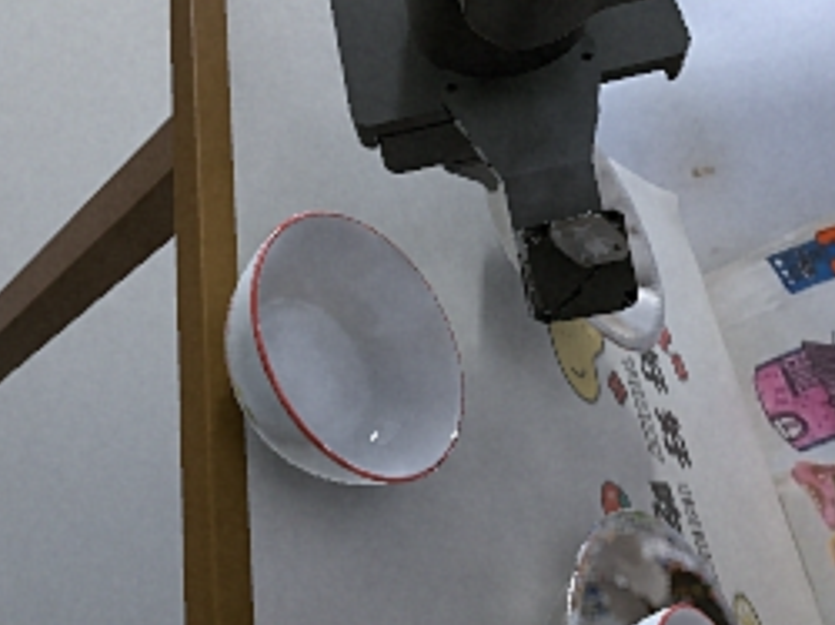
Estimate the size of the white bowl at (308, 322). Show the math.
Real span ≈ 8.2 cm
Edges: (250, 264), (443, 457)
Span in pixels = √((443 - 250)² + (457 - 264)²) = 273 px
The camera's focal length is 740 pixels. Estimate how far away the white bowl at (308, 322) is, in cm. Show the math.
Distance = focal length · real span / span in pixels = 740 · 8.2 / 273 = 22.2 cm
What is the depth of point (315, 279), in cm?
24.9
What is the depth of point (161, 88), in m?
1.120
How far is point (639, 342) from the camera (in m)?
0.342
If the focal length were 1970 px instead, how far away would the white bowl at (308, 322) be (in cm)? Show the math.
Distance = focal length · real span / span in pixels = 1970 · 8.2 / 273 = 59.2 cm
